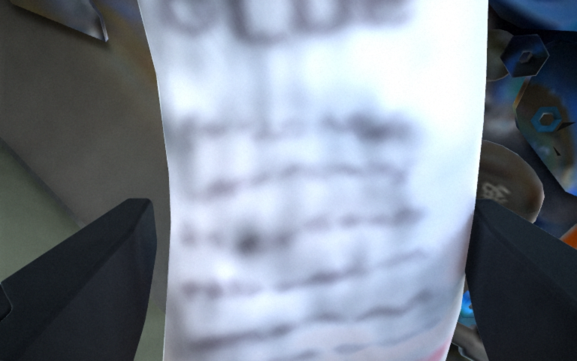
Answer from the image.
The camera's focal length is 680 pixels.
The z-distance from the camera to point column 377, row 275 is four inches.
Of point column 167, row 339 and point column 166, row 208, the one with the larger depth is point column 166, row 208.
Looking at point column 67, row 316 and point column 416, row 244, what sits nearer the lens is point column 67, row 316.
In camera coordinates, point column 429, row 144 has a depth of four inches.
